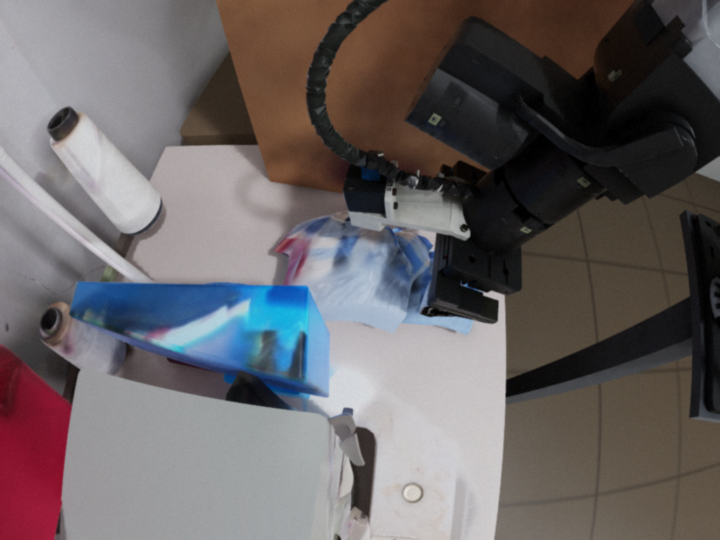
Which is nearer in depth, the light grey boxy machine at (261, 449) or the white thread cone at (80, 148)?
light grey boxy machine
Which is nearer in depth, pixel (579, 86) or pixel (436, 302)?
pixel (579, 86)
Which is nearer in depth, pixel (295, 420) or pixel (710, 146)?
pixel (710, 146)
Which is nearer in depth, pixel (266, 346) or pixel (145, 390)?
pixel (145, 390)
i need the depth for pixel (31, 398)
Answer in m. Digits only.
0.196
